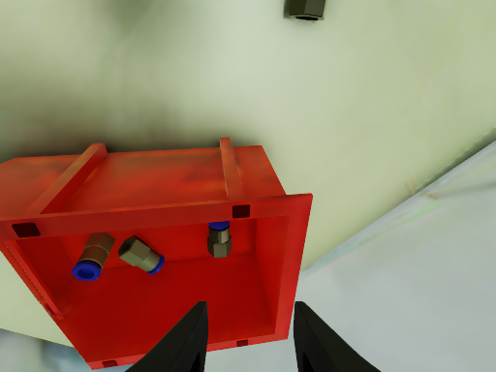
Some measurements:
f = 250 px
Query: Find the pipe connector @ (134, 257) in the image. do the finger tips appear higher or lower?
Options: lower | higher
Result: lower
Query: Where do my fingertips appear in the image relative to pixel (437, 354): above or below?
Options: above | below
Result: above
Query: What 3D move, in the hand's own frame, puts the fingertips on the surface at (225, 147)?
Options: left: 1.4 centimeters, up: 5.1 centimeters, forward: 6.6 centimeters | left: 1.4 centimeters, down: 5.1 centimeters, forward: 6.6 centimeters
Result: left: 1.4 centimeters, up: 5.1 centimeters, forward: 6.6 centimeters
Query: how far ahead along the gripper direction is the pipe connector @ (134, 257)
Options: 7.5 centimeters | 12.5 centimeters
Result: 7.5 centimeters
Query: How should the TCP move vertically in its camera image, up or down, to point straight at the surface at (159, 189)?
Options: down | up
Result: up
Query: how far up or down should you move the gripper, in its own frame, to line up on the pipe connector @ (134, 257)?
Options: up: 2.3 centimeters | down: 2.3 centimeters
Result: down: 2.3 centimeters
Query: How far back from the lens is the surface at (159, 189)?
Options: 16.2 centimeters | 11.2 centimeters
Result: 11.2 centimeters
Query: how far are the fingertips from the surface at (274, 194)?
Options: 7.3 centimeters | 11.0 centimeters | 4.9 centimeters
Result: 4.9 centimeters
